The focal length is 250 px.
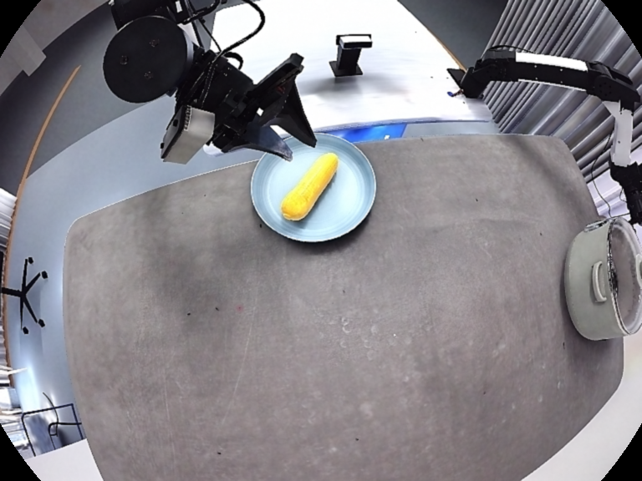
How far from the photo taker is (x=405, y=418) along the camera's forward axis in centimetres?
30.6

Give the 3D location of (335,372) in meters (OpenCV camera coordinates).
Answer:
(0.021, 0.188, 0.331)

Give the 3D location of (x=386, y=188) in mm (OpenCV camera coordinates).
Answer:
(110, -88, 413)

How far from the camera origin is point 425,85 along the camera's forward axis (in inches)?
19.26

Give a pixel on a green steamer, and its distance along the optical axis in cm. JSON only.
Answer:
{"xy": [588, 260], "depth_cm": 28.3}

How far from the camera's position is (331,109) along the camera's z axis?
0.460m

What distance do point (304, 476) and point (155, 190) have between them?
57.0 cm

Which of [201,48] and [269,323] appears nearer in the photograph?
[201,48]

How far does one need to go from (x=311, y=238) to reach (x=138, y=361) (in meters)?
0.371

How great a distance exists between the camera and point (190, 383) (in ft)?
1.051

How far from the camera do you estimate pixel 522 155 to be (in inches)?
17.52

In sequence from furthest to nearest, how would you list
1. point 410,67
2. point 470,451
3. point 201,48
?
1. point 410,67
2. point 470,451
3. point 201,48

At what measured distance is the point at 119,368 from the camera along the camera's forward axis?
31.9cm

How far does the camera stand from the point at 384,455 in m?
0.287

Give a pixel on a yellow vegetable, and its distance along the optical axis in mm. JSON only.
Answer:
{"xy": [295, 200], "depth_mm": 358}

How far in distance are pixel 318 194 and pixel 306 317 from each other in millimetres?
183

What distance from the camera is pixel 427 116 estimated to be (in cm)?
46.4

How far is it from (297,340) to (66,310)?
0.526 metres
